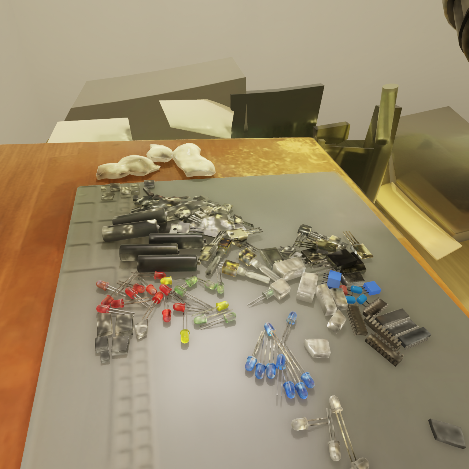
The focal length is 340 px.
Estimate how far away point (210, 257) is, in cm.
29.3
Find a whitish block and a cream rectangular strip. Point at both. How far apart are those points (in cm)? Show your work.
Whitish block: at (337, 324), depth ≈ 23.8 cm
Cream rectangular strip: at (406, 219), depth ≈ 124.5 cm
Difference across the image ≈ 56.6 cm
Depth difference = 124.5 − 23.8 = 100.7 cm
Total distance = √(difference across the image² + depth difference²) = √(56.6² + 100.7²) = 115.5 cm
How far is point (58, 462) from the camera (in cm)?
16.8
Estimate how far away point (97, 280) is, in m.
0.26
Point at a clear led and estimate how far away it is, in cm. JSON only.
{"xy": [332, 400], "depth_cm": 19.7}
